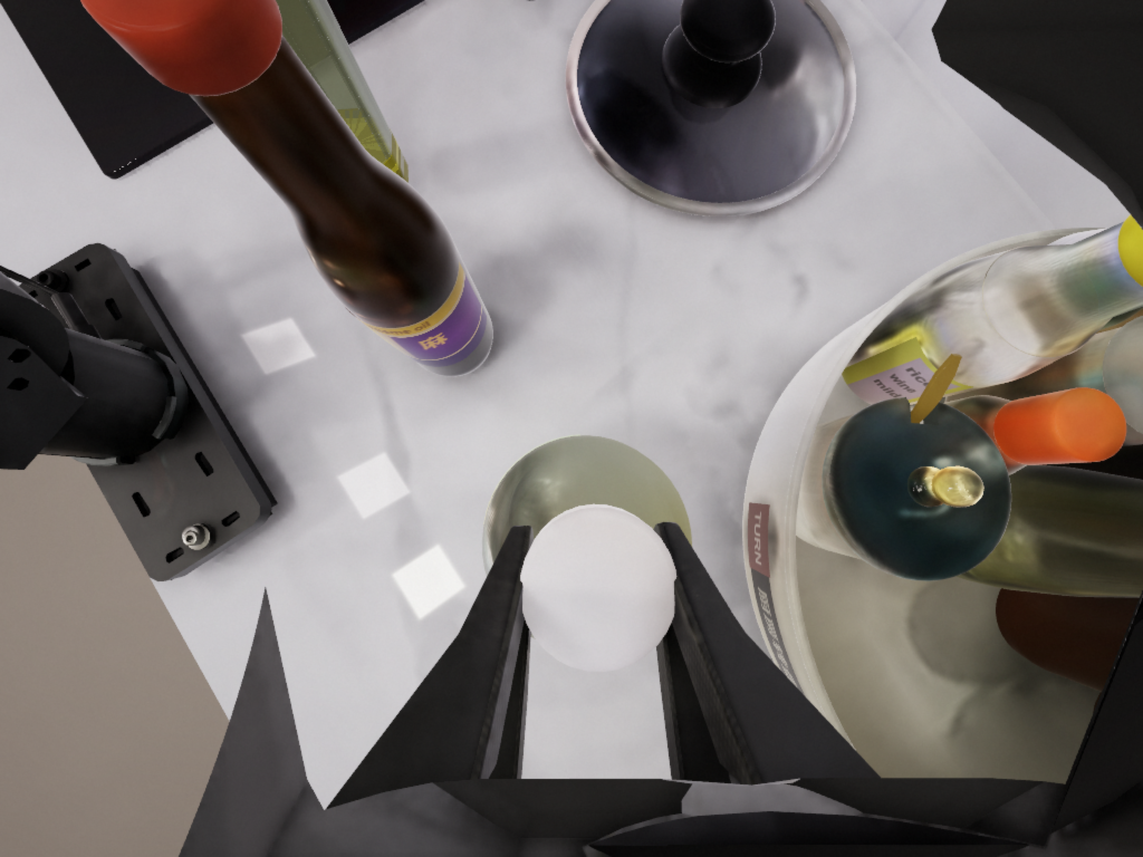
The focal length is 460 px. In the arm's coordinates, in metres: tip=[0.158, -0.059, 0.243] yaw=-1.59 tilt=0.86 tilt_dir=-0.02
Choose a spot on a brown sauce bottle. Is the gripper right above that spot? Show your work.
Brown sauce bottle: pixel (396, 275)
Spot straight below the gripper: (579, 507)
Error right in the picture ≈ -0.068 m
Error up in the picture ≈ 0.087 m
Picture right, in the arm's axes = (cos(yaw), sin(yaw)) = (cos(-1.59), sin(-1.59)) = (-0.019, -1.000)
Picture up, in the arm's axes = (-sin(yaw), cos(yaw)) = (1.000, -0.019)
Move = error right × picture right + error up × picture up = -0.068 × (-0.019, -1.000) + 0.087 × (1.000, -0.019) = (0.088, 0.066) m
Target = tip + move = (0.158, -0.059) + (0.088, 0.066) = (0.246, 0.007) m
Length of the move = √(0.088² + 0.066²) = 0.110 m
Lined up (within 0.02 m)? 0.110 ≥ 0.02, so no
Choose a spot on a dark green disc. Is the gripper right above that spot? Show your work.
Dark green disc: pixel (908, 500)
Spot straight below the gripper: (579, 507)
Error right in the picture ≈ 0.128 m
Error up in the picture ≈ 0.006 m
Picture right, in the arm's axes = (cos(yaw), sin(yaw)) = (cos(-1.59), sin(-1.59)) = (-0.019, -1.000)
Picture up, in the arm's axes = (-sin(yaw), cos(yaw)) = (1.000, -0.019)
Move = error right × picture right + error up × picture up = 0.128 × (-0.019, -1.000) + 0.006 × (1.000, -0.019) = (0.004, -0.128) m
Target = tip + move = (0.158, -0.059) + (0.004, -0.128) = (0.162, -0.187) m
Length of the move = √(0.004² + (-0.128)²) = 0.128 m
Lined up (within 0.02 m)? 0.128 ≥ 0.02, so no
